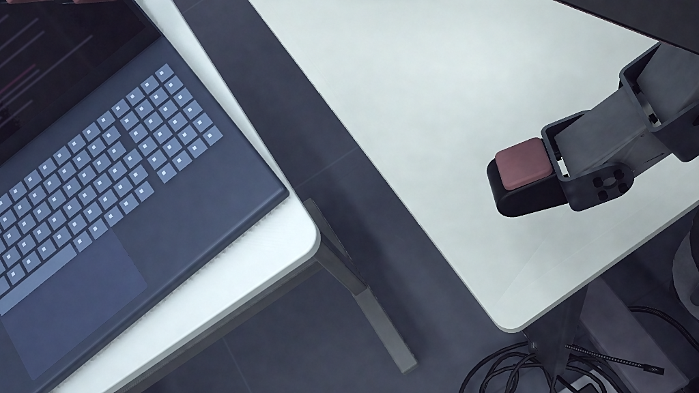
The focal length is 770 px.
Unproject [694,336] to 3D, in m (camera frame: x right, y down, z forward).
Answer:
(0.521, 0.212, 1.155)

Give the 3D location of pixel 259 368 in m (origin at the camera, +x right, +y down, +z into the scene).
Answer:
(-0.153, 0.294, 1.309)

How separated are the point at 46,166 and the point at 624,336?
77.4 cm

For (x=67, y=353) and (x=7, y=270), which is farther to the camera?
(x=7, y=270)

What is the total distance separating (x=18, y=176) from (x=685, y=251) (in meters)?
0.77

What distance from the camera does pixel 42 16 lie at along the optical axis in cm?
68.0

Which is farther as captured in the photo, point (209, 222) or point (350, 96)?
point (209, 222)

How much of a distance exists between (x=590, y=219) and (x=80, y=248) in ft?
1.41

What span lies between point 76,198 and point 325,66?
0.26m

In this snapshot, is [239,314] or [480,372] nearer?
[239,314]

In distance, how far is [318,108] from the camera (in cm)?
145.6

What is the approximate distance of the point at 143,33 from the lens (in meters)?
0.72

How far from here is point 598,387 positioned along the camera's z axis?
1.14 m

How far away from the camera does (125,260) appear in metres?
0.66

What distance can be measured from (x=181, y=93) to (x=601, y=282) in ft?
2.21

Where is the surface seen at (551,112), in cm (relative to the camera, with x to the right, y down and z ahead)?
(14.8, -6.1, 56.0)

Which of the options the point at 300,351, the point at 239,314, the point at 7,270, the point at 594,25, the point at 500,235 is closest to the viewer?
the point at 500,235

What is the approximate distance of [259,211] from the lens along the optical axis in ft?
2.12

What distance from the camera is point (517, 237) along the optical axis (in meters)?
0.54

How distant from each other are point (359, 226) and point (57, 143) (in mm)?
702

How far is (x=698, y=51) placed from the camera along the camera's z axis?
0.16 metres

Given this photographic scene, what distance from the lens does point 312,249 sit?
642 millimetres

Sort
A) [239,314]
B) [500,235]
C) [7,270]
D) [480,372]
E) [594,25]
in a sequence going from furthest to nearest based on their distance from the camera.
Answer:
[480,372]
[239,314]
[7,270]
[594,25]
[500,235]
